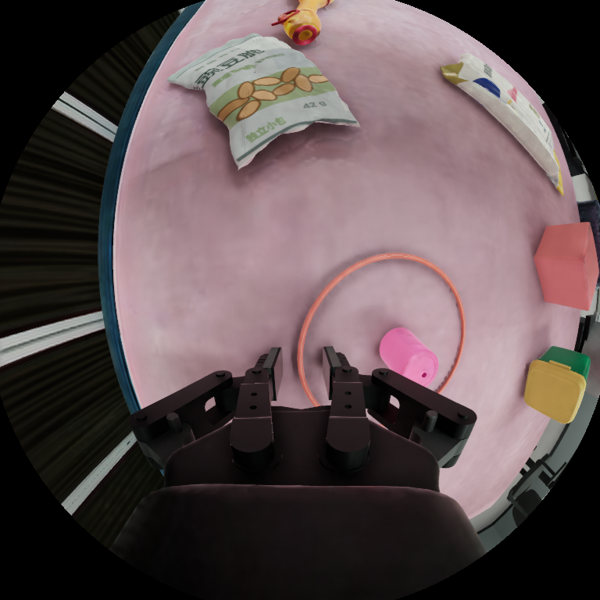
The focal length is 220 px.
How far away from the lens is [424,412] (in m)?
0.067

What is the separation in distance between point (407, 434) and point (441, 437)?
21 millimetres

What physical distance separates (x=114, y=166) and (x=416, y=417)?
1.027ft

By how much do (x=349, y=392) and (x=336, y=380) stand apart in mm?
19

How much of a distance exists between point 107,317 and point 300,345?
19.6 centimetres

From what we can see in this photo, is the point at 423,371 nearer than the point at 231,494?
No

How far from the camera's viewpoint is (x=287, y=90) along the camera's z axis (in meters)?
0.103

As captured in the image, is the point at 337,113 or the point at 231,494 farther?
the point at 337,113

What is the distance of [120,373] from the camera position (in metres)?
0.166

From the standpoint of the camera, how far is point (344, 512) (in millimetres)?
16

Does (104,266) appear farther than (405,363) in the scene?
Yes

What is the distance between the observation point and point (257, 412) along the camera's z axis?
6.5cm

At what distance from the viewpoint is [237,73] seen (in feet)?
0.317

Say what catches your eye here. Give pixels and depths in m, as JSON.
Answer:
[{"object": "green yellow box", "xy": [531, 377], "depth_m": 0.144}, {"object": "reddish block", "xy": [540, 257], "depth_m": 0.126}, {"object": "orange ring", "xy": [445, 276], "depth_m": 0.140}, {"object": "light green snack bag", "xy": [274, 96], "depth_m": 0.103}]

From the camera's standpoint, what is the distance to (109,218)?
144 millimetres

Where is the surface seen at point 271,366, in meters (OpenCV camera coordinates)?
(-0.016, 0.037, 0.116)

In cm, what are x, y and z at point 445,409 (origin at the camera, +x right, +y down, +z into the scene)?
(5.5, 4.2, 6.2)

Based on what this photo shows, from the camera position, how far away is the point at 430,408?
2.55 inches
